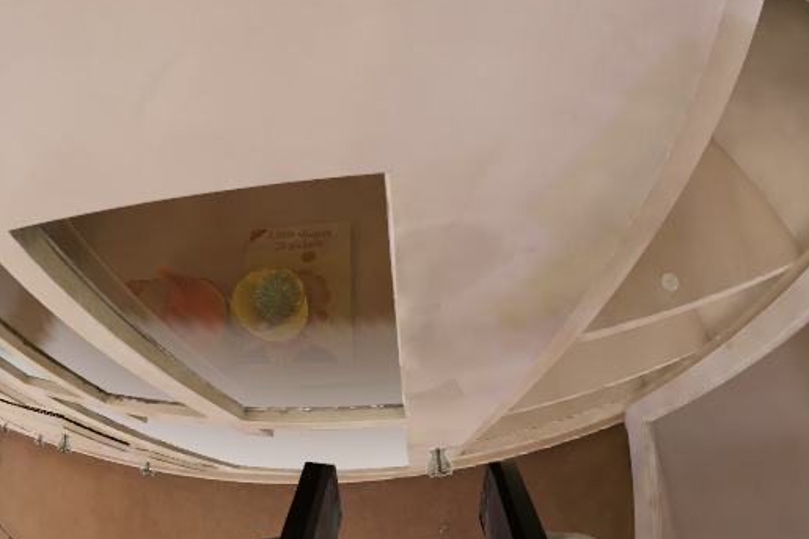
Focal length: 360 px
From the fingertips, how far forward (along the gripper axis) is the surface at (635, 300)? Reply in plain English. Ignoring sideways offset, the surface at (635, 300) is ahead of the fingertips along the approach axis by 8.0 in.
need to line the fingers up with the surface at (635, 300), which way, left or right? Reply in plain English. The surface at (635, 300) is positioned to the gripper's right.
so is the surface at (621, 275) left of the tool tip or what
Yes or no? no
What's the straight-line gap from fingertip to the surface at (428, 330)? Reply in plain English. The separation between the fingertips and the surface at (428, 330) measures 1.8 in.
